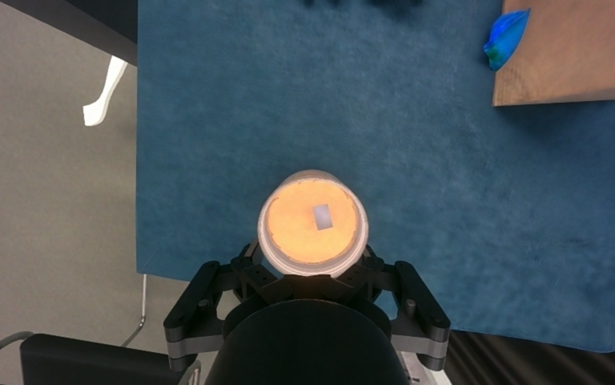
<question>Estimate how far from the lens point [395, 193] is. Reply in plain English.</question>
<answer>The depth of point [395, 193] is 21.9 cm.</answer>
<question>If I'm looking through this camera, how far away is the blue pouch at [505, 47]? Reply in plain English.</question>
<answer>The distance from the camera to the blue pouch at [505, 47] is 17.6 cm.</answer>
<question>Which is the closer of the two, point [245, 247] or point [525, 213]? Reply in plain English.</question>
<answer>The nearer to the camera, of point [245, 247] and point [525, 213], is point [245, 247].</answer>
